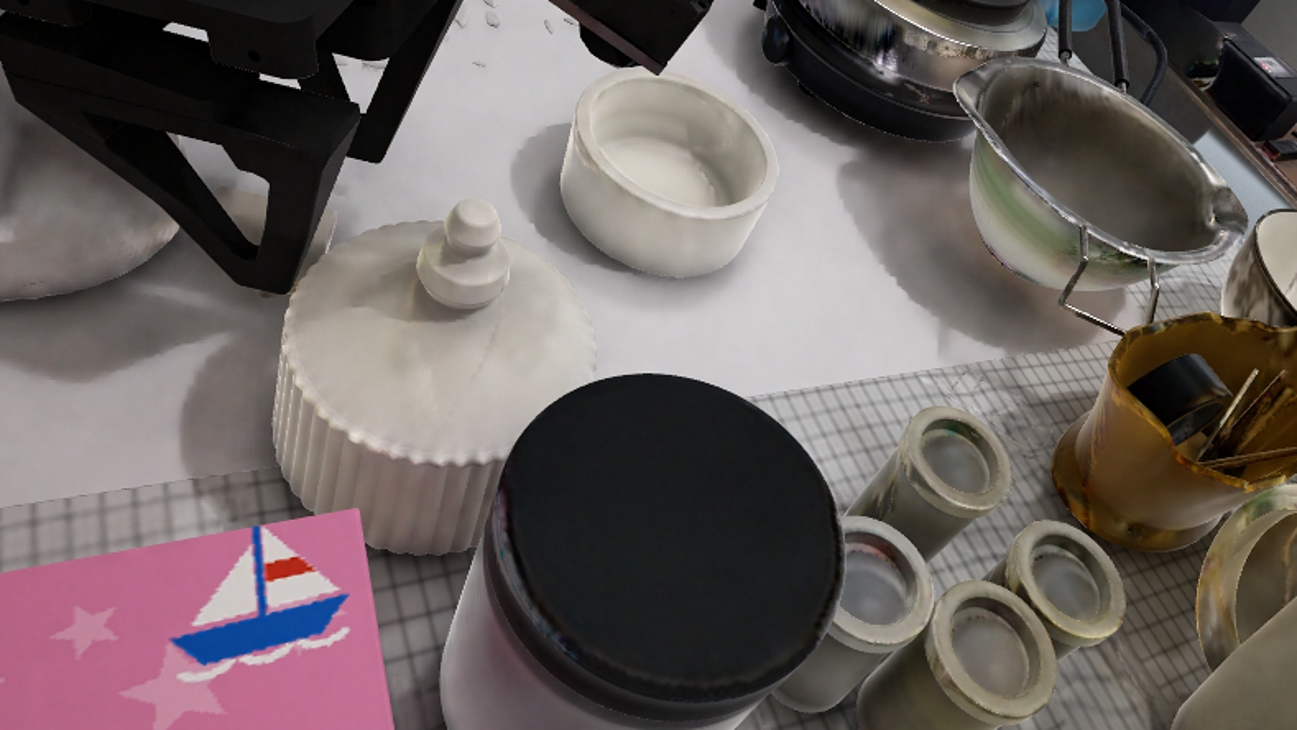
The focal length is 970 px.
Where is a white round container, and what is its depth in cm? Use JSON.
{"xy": [674, 189], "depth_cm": 37.5}
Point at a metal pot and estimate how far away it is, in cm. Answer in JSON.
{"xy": [1049, 150], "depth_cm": 46.1}
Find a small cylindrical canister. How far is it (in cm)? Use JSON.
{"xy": [931, 707], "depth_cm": 23.7}
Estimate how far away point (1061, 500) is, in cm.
35.2
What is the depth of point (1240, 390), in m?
0.377
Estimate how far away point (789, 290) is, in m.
0.371
